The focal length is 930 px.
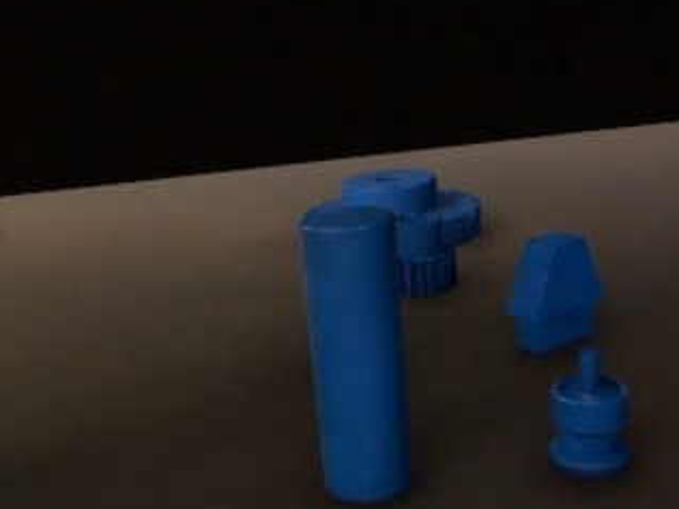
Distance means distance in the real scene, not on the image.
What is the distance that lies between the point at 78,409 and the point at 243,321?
63 mm

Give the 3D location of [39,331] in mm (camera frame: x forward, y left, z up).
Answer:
(265, 88, -23)

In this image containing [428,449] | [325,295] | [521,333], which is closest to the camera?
[325,295]

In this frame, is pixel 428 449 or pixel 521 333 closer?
pixel 428 449

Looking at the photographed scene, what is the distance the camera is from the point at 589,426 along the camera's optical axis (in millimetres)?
156

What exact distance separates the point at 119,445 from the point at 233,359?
4.8 cm

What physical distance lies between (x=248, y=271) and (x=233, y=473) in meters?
0.140

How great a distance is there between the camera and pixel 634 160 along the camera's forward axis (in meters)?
0.425

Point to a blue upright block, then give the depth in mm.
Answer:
[555,312], 212 mm

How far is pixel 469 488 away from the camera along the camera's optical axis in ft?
0.528

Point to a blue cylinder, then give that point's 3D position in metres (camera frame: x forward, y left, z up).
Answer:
[338, 297], at (0.147, 0.000, -0.007)

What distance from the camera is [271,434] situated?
18.7cm

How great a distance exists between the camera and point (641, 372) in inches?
7.98

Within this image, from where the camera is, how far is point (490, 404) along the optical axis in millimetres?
193

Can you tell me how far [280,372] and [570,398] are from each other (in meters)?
0.081

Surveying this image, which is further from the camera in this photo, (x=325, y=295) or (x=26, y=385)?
(x=26, y=385)

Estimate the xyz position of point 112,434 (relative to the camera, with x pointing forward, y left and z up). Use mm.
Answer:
(193, 49, -39)

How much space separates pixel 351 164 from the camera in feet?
1.592

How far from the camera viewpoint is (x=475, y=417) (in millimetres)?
188
